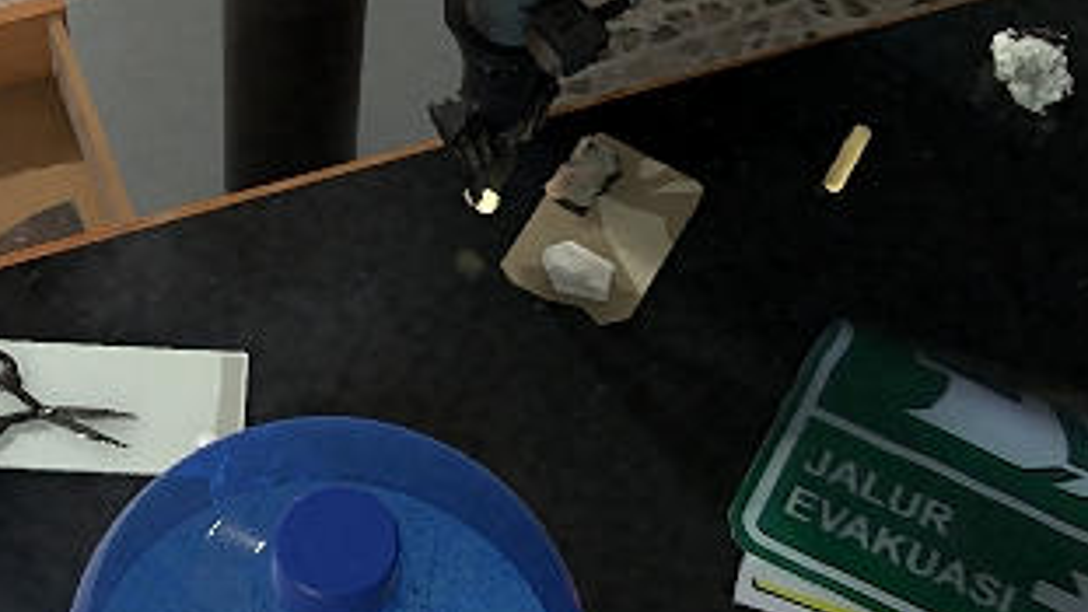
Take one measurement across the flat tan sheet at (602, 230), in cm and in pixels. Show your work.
Actual size ~ 10.0 cm
Endpoints: (545, 196), (660, 265)
Apparent size = sqrt((660 - 545)**2 + (265 - 196)**2) = 134 px
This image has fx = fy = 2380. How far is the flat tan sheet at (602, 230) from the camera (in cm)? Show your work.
Distance = focal length * actual size / apparent size = 2380 * 10.0 / 134 = 177.6 cm
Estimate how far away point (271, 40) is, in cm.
206.9
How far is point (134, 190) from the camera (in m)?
2.34
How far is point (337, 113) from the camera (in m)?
2.18
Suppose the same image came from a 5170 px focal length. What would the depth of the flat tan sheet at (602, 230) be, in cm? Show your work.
Distance = focal length * actual size / apparent size = 5170 * 10.0 / 134 = 385.8 cm
